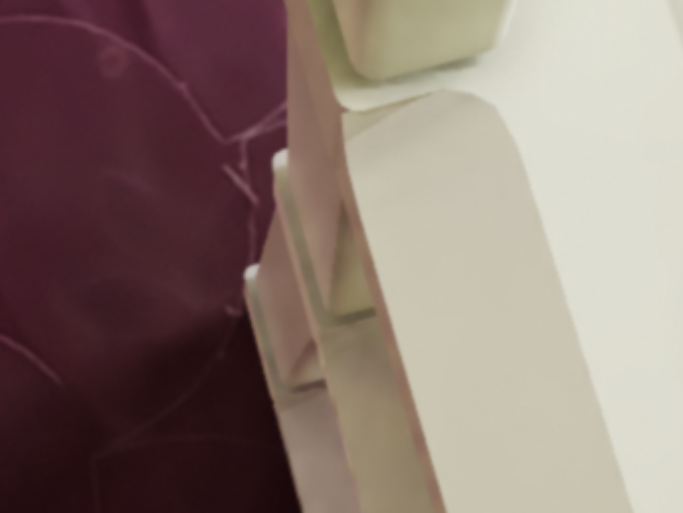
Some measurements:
[request] Could you check which is nearer to the camera, point (468, 4) or point (301, 131)?
[reply] point (468, 4)
[request] Checking: how far is point (426, 309) from my camera right now (cm)? Leave out the unit.
[reply] 24.0
[request] Need depth of point (676, 420) from the camera. (in cm) Leave out the unit.
[reply] 22.7
[request] Give the depth of point (549, 335) relative to the camera. (in cm) Leave out the unit.
[reply] 23.1
[request] Is the separation between point (377, 510) and the camera under 90 cm?
[reply] Yes.
[request] Give the depth of point (487, 80) relative to the camera. (in cm) Leave out the unit.
[reply] 23.7
